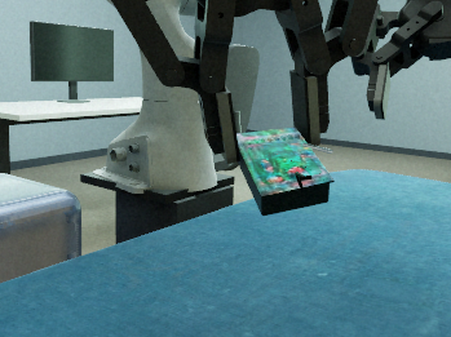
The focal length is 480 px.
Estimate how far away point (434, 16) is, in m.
0.37
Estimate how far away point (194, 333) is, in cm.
36.3
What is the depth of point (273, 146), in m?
0.24
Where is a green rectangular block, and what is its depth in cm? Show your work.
Pixel: (288, 162)
Opposite edges: (243, 175), (324, 166)
Span in pixels = sqrt((324 - 243)^2 + (175 - 166)^2) = 81 px
Actual span ≈ 4.0 cm
Depth = focal length * actual span / span in pixels = 480 * 4.0 / 81 = 23.7 cm
